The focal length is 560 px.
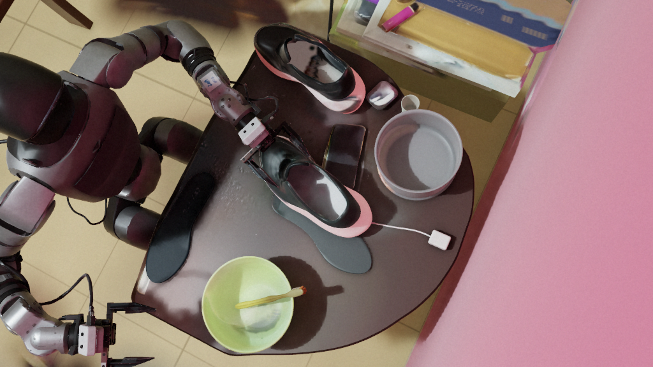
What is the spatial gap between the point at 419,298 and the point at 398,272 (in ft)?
0.22

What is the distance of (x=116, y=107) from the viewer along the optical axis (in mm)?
997

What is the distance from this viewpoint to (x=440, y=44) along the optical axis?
1572mm

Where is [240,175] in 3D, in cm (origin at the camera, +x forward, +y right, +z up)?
(125.4, -19.4, 1.8)

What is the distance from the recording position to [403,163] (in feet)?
3.96

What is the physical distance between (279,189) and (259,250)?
0.15 metres

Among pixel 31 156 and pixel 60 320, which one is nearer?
pixel 31 156

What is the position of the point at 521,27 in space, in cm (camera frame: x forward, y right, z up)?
(153.2, 53.5, 42.9)

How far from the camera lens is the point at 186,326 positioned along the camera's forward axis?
119.9 centimetres

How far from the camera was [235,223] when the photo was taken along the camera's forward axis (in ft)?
4.04

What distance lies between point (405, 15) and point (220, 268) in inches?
35.50

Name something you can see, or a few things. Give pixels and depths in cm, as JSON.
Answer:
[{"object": "rounded case", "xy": [386, 94], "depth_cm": 122.6}, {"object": "black shoe insole", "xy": [178, 220], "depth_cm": 124.6}, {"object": "pot", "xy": [418, 167], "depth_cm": 120.2}, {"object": "box", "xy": [467, 40], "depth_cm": 155.9}]

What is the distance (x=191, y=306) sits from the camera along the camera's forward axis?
1.21m

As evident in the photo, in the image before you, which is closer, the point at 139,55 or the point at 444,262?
the point at 139,55

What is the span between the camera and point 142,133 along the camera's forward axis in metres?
1.35

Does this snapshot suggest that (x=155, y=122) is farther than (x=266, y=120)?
Yes

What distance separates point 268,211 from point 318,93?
11.08 inches

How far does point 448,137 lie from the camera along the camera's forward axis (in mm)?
1188
